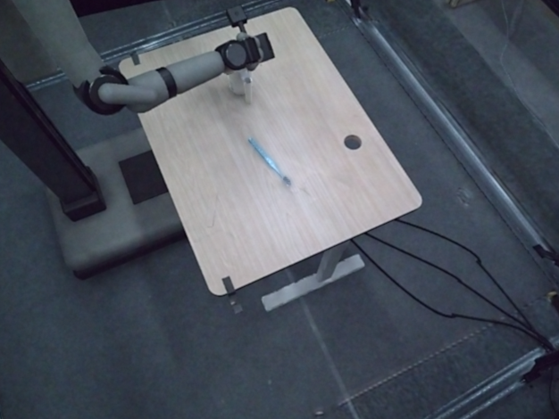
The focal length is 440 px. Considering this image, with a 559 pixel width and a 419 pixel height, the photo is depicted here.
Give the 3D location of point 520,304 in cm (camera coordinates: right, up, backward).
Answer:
(92.2, -36.5, -167.1)

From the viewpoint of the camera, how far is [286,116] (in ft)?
4.121

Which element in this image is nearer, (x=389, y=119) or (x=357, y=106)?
(x=357, y=106)

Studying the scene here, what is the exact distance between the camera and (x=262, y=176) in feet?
3.849

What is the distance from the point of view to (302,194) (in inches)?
45.36

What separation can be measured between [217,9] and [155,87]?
65.10 inches

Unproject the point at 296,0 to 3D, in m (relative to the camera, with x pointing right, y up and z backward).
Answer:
(0.088, 1.116, -2.329)

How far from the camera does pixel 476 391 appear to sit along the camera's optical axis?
4.986 ft

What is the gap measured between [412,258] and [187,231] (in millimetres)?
1005

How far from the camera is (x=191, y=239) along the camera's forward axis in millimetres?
1094

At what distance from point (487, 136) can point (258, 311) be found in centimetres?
129.8

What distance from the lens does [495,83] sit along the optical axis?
2121mm

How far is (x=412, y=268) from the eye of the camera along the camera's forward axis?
1722mm

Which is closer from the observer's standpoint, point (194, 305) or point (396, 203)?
point (396, 203)

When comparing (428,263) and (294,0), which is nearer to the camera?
(428,263)

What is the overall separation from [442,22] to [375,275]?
144.7cm

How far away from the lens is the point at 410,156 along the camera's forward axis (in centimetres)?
193.8
